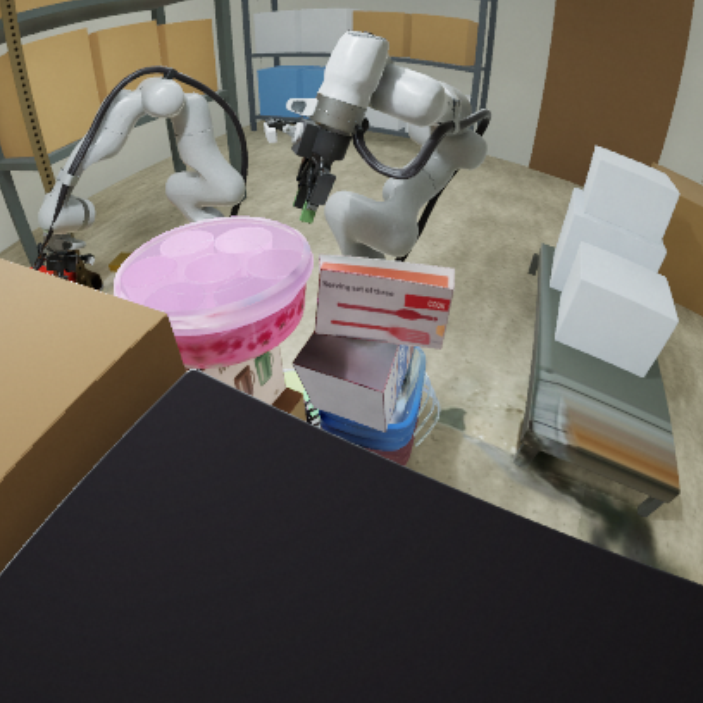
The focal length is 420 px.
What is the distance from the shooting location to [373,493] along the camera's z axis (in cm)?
28.7

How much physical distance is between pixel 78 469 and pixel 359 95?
64.1cm

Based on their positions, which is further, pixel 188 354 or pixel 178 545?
pixel 188 354

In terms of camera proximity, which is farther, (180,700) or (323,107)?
(323,107)

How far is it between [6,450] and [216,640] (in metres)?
0.217

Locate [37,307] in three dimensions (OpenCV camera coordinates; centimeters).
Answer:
(-34.5, -5.3, 36.9)

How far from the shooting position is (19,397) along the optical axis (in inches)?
10.99

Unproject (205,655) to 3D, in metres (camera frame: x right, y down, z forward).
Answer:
(-0.085, 0.184, 0.195)

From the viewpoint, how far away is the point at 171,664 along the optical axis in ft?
0.614

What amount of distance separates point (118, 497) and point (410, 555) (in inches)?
8.60

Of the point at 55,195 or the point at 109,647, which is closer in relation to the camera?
the point at 109,647

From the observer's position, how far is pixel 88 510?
10.06 inches

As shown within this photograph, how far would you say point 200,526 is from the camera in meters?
0.259

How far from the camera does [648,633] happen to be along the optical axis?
20.0 centimetres

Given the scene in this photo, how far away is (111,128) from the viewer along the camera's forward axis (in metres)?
0.815

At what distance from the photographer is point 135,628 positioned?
20.0cm

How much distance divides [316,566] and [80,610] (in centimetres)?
16.9
